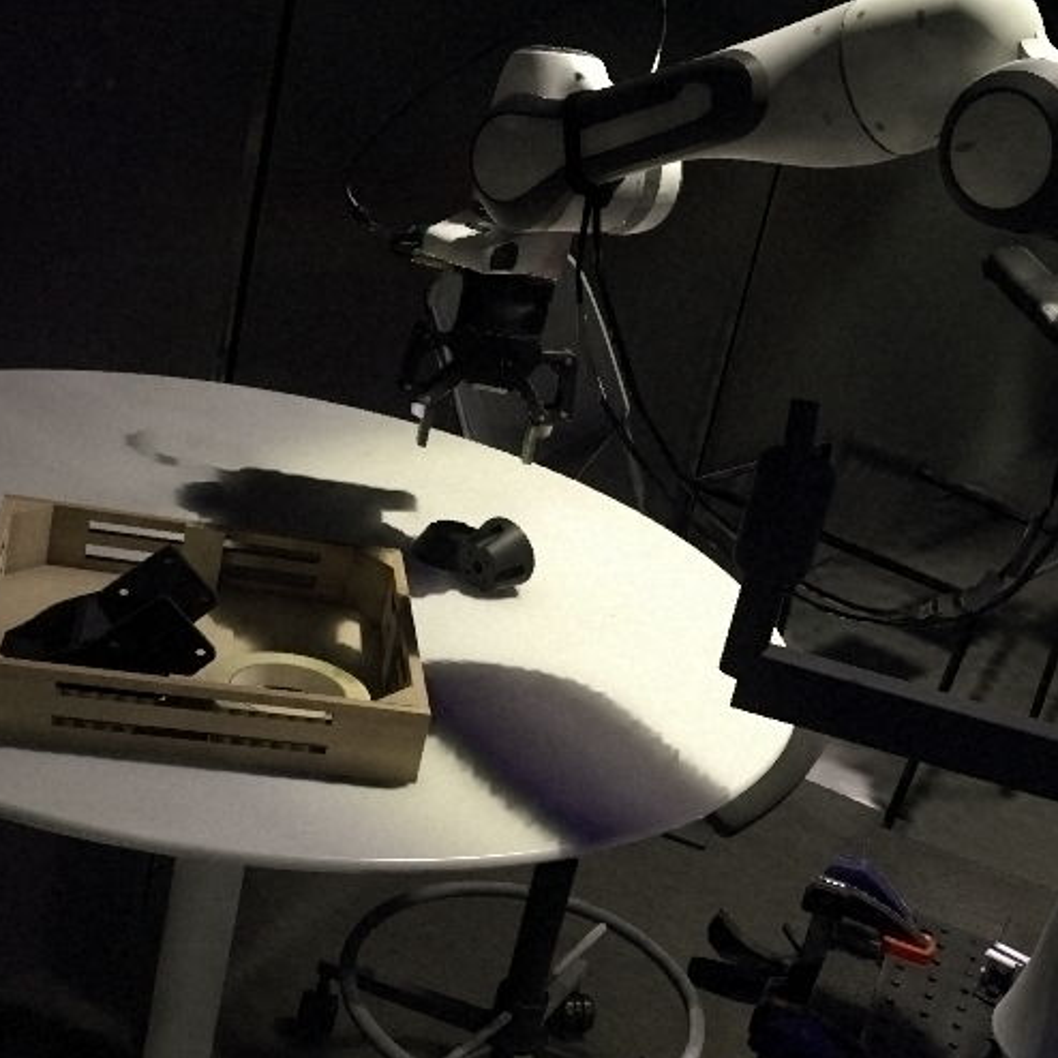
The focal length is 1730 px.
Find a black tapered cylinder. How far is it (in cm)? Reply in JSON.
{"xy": [508, 547], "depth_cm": 145.4}
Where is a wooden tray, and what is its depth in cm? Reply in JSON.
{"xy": [360, 637], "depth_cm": 132.8}
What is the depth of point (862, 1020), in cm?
126.2
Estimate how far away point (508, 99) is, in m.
1.274
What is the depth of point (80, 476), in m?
1.502
